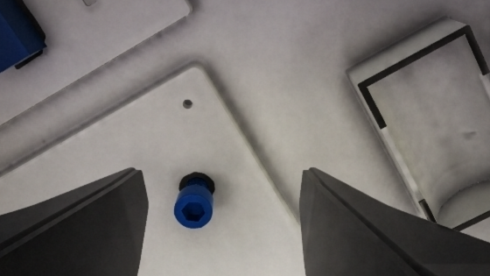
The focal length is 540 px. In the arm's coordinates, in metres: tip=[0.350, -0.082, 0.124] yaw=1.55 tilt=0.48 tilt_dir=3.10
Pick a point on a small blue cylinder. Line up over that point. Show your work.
Small blue cylinder: at (192, 202)
Where the gripper would land: (231, 79)
Error right in the picture: about -0.013 m
Error up in the picture: about -0.037 m
Picture right, in the arm's axes = (cos(yaw), sin(yaw)) = (cos(1.55), sin(1.55)) = (0.021, 1.000)
Picture up, in the arm's axes = (-sin(yaw), cos(yaw)) = (-1.000, 0.021)
Move = error right * picture right + error up * picture up = -0.013 * (0.021, 1.000) + (-0.037) * (-1.000, 0.021) = (0.037, -0.014) m
Target = tip + move = (0.350, -0.082) + (0.037, -0.014) = (0.387, -0.096) m
Length of the move = sqrt(0.037^2 + (-0.014)^2) = 0.040 m
Lined up already (within 0.02 m)? 0.040 >= 0.02, so no
